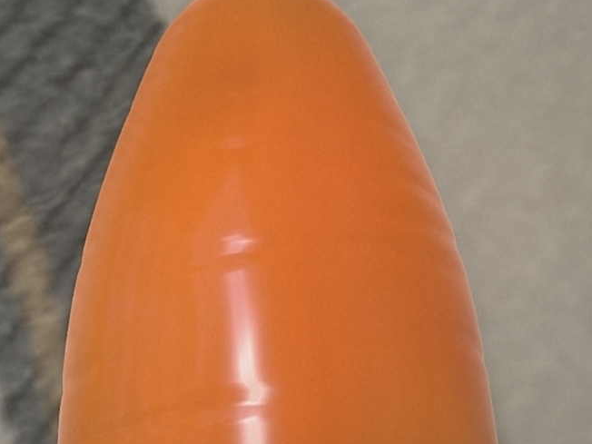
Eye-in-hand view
The z-distance from the camera to the surface at column 407, row 326 is 7.5 cm.
distance from the surface at column 210, row 38 to the surface at column 308, row 284 is roughly 2.9 cm
The depth at the orange toy carrot at column 259, row 422 is 6.9 cm.
Seen from the camera, of the surface at column 210, row 38 and the surface at column 270, row 435 the further one is the surface at column 210, row 38.
The camera is separated from the surface at column 61, row 432 by 8.1 cm.
